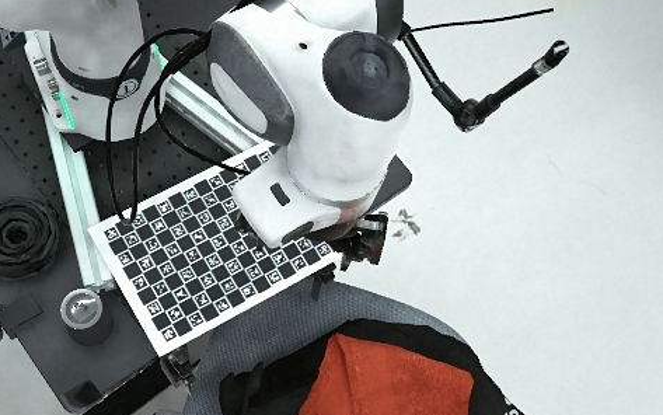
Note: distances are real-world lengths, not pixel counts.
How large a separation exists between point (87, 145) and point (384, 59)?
2.344ft

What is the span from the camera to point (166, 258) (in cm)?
121.5

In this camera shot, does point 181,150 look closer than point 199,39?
No

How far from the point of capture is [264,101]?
0.696m

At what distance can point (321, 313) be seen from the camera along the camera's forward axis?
4.907 ft

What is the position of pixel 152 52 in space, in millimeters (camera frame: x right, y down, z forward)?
(-243, -209, 1234)

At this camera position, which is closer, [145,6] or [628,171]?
[145,6]

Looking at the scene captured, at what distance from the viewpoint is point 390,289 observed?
83.49 inches

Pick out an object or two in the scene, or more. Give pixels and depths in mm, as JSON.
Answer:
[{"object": "small steel pot", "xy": [98, 334], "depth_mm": 1187}]

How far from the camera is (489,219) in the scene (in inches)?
87.46

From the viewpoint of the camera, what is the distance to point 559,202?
2261 mm

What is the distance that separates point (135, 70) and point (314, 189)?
508 mm

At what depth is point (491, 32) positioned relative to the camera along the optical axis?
8.016 ft

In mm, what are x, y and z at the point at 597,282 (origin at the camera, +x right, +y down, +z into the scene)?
(648, 183, 2184)

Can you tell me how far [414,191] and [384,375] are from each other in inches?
39.61

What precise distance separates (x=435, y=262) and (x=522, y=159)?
0.374 m

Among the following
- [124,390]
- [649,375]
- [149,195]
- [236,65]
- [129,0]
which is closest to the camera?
[236,65]

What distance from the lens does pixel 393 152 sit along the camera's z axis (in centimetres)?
71.2
